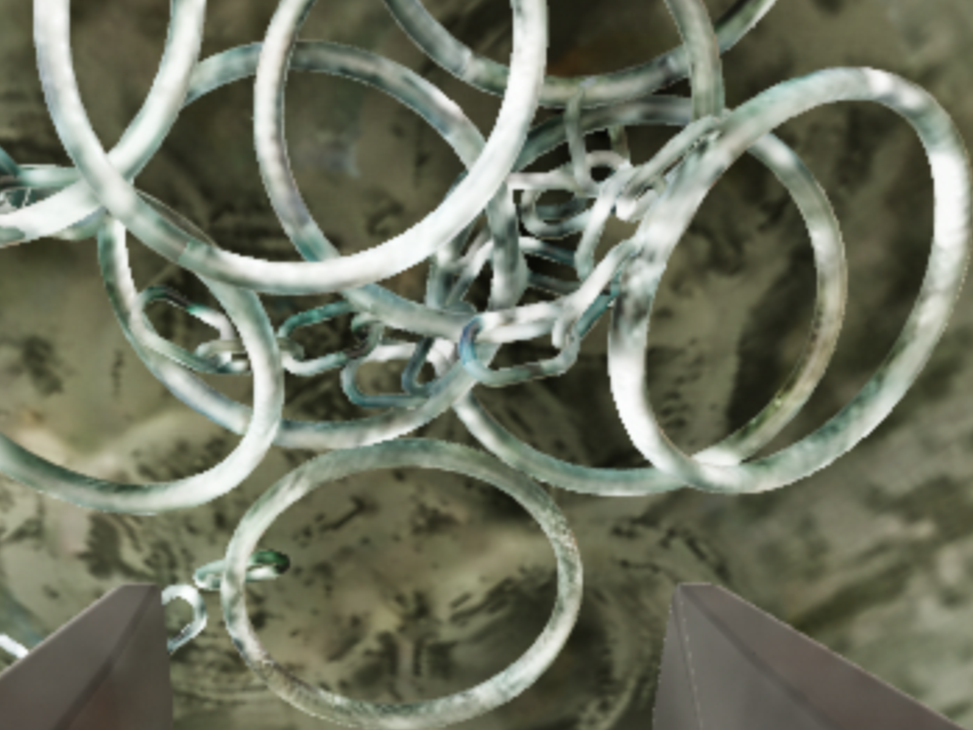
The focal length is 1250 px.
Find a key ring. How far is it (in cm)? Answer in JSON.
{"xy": [795, 461], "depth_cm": 8.2}
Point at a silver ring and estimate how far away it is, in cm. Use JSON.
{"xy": [458, 706], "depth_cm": 10.0}
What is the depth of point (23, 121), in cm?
8.0
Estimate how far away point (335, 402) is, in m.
0.090
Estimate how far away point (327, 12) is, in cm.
7.6
